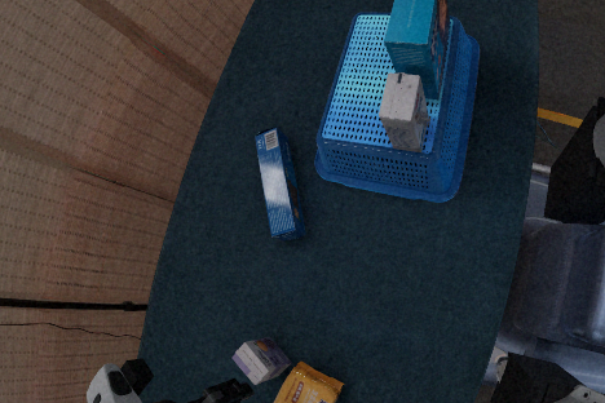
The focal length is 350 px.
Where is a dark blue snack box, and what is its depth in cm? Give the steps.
Location: (281, 221)
Endpoints: (268, 129), (289, 240)
Span in pixels = sqrt((289 - 268)^2 + (240 - 129)^2) = 113 px
Actual span ≈ 21.4 cm
Distance from the camera = focal length * actual span / span in pixels = 350 * 21.4 / 113 = 66.3 cm
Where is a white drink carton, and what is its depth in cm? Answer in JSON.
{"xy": [407, 131], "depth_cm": 42.0}
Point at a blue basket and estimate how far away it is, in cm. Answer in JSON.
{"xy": [437, 169], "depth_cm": 50.2}
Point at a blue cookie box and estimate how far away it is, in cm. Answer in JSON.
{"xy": [419, 35], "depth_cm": 37.3}
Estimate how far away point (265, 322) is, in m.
0.630
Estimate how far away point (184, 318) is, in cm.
70.1
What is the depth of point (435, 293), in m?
0.533
